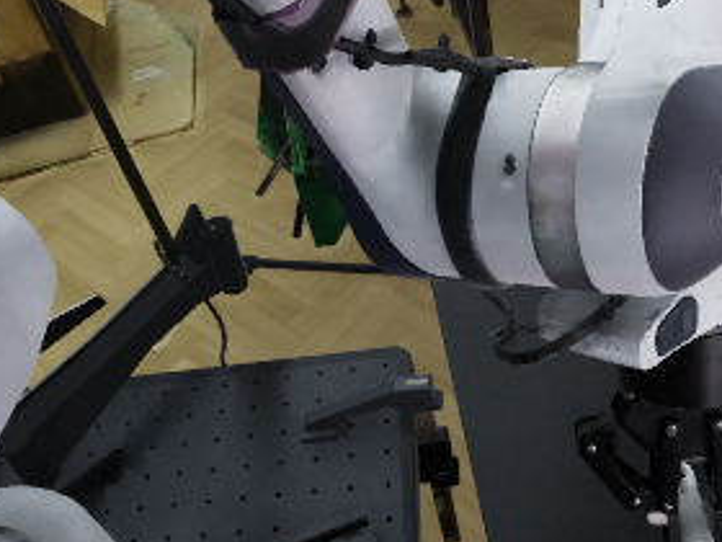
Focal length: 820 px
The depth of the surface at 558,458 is 64 centimetres.
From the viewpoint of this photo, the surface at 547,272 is 34 centimetres away.
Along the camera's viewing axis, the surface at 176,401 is 76 centimetres out.
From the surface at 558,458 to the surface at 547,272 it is 34 centimetres.
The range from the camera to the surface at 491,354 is 72 centimetres.
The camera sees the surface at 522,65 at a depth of 36 centimetres.
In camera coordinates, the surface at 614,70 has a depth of 32 centimetres.
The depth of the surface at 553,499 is 62 centimetres.
